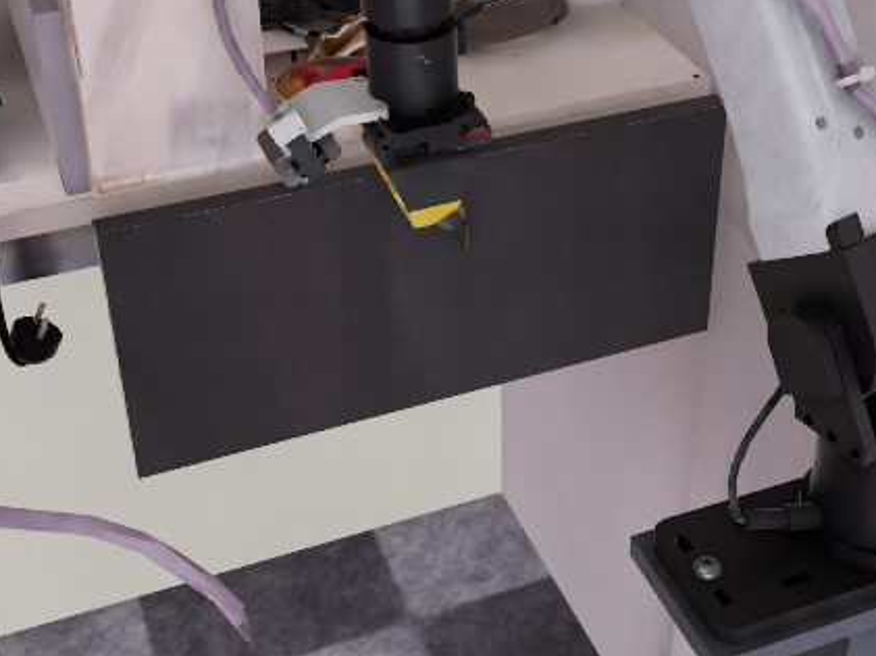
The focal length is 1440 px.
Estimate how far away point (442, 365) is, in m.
1.064
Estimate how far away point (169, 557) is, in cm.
52.5
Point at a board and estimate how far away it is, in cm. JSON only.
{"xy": [53, 67], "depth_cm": 89.0}
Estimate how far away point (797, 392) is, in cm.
60.7
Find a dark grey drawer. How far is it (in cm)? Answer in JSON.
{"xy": [548, 257], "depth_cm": 105.4}
